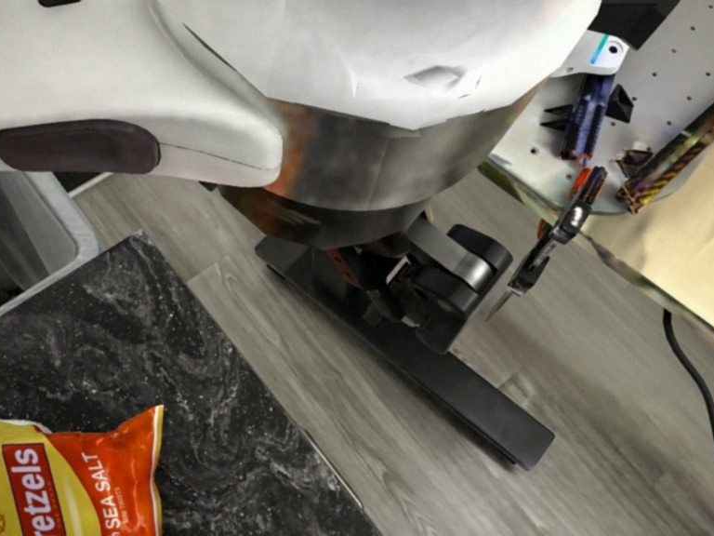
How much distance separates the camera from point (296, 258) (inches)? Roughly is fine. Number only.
59
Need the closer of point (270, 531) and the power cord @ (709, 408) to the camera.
point (270, 531)
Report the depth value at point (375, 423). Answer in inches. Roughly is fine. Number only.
58
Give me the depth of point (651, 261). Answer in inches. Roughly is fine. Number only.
26
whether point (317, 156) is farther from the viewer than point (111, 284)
no
